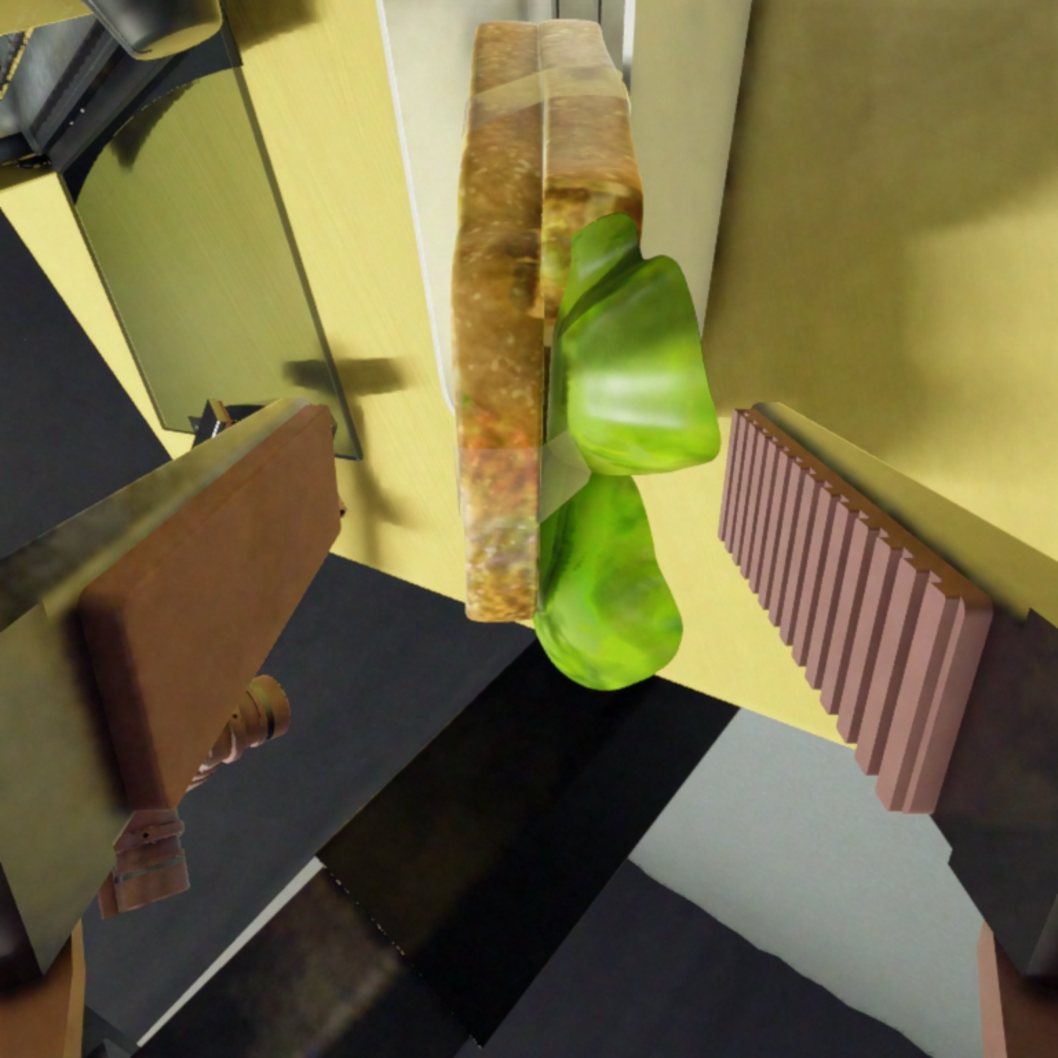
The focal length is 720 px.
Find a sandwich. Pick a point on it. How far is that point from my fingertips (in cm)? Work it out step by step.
Where the fingertips would meet: at (530, 463), depth ≈ 10.8 cm
Sandwich: at (597, 369), depth ≈ 11.1 cm
Ahead = object depth - fingertip depth = 11.1 - 10.8 = 0.3 cm
Right of the fingertips ≈ 1.0 cm
Down from the fingertips ≈ -1.5 cm
Distance = √(ahead² + right² + down²) = √(0.3² + 1.0² + (-1.5)²) = 1.8 cm
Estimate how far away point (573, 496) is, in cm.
14.0
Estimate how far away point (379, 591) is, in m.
1.54
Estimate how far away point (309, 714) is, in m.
1.47
